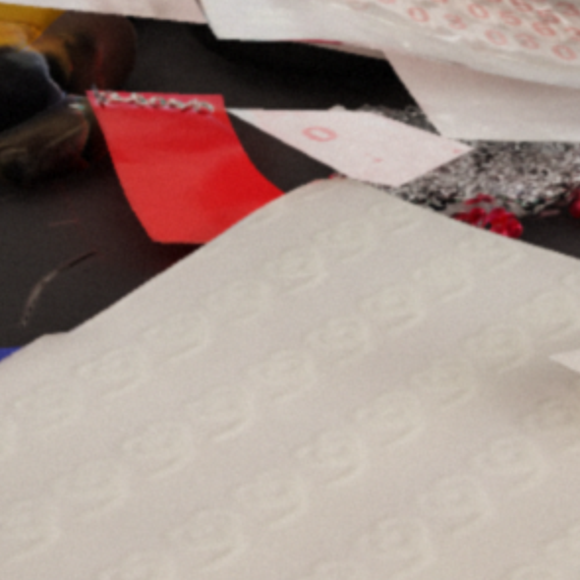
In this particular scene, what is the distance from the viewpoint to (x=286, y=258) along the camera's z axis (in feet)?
1.380

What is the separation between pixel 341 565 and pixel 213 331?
67mm

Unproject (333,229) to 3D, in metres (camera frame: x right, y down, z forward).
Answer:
(0.007, -0.010, 0.429)

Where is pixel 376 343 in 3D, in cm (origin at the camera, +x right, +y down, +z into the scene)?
(1.3, 0.8, 39.8)

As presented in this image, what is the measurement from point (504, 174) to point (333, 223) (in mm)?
45

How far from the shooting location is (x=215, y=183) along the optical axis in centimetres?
46.1

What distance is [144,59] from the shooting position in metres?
0.544

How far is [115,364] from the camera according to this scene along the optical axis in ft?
1.289

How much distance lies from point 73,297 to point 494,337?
75 mm

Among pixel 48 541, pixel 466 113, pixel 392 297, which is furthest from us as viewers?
pixel 466 113

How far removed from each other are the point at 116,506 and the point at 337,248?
8.3 centimetres

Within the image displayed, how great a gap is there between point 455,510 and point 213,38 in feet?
0.661

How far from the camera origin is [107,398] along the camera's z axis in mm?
384

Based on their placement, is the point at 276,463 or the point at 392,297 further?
the point at 392,297

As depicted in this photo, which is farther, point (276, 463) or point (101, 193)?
point (101, 193)

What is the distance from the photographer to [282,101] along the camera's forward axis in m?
0.519

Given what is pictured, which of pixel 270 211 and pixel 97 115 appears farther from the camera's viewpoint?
pixel 97 115

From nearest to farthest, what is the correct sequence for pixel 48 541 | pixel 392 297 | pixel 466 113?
pixel 48 541 < pixel 392 297 < pixel 466 113

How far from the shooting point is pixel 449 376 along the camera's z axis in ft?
1.277

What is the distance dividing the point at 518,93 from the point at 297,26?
5.0 cm

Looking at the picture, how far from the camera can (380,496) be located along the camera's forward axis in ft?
1.180

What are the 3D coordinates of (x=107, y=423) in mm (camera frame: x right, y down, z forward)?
(-27, 19, 377)

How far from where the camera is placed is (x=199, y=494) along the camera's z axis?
0.360 m
